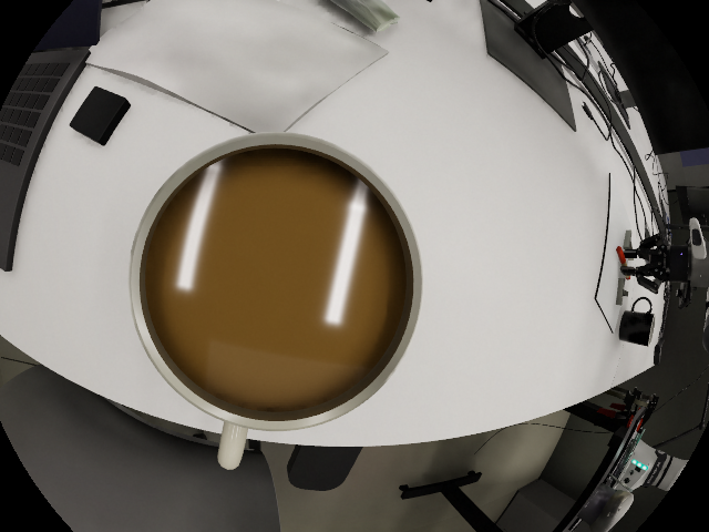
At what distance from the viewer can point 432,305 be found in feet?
0.715

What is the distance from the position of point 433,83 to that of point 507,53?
0.616 ft

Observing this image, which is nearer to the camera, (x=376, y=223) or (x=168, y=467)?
(x=376, y=223)

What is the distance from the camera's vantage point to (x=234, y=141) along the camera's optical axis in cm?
6.1

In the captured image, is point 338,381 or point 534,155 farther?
point 534,155

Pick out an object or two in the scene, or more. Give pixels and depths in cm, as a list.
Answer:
- white board (614, 229): 36.5 cm
- mug (298, 246): 8.0 cm
- black cup (641, 334): 35.0 cm

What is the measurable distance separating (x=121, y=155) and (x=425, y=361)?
304 millimetres

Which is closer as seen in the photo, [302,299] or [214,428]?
[302,299]

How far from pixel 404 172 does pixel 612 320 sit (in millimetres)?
579

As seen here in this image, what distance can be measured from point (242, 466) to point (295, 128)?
1.546 ft

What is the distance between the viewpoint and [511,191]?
24.9 cm

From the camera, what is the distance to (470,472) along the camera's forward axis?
1231 mm

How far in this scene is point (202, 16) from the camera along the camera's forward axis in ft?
0.439

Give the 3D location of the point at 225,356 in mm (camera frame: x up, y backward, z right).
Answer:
(-28, -73, -40)

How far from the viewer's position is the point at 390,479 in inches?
41.61

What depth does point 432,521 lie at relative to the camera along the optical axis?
120.0 cm

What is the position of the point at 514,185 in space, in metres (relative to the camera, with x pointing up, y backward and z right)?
(0.089, -0.251, 0.178)

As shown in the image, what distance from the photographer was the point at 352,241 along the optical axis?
85 mm
